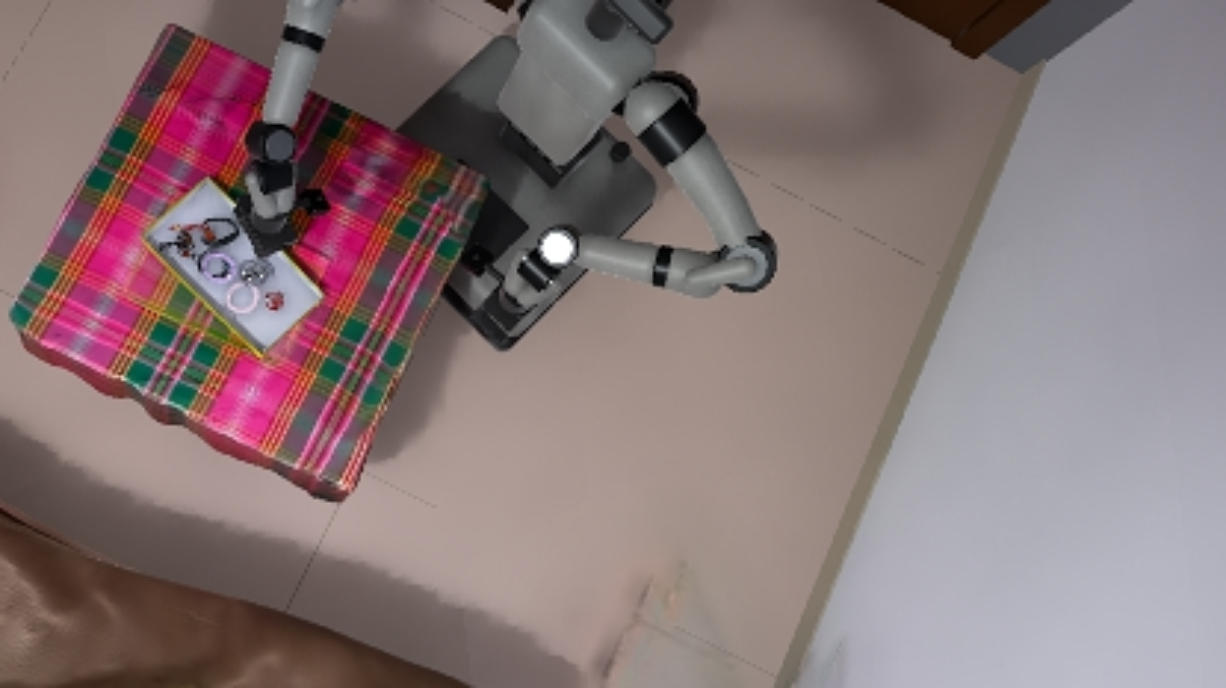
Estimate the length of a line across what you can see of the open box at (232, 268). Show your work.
Physical span ≈ 28.9 cm
Edges: (171, 206), (291, 327)
Span in the image = √((291 − 171)² + (327 − 206)²) = 170 px
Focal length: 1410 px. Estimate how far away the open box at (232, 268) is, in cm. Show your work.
Distance from the camera = focal length × physical span / span in the image = 1410 × 28.9 / 170 = 239.7 cm
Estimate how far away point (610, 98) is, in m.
2.126
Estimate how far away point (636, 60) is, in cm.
211.5
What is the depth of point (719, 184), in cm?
204.9
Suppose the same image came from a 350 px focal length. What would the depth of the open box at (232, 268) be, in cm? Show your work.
Distance from the camera = focal length × physical span / span in the image = 350 × 28.9 / 170 = 59.5 cm
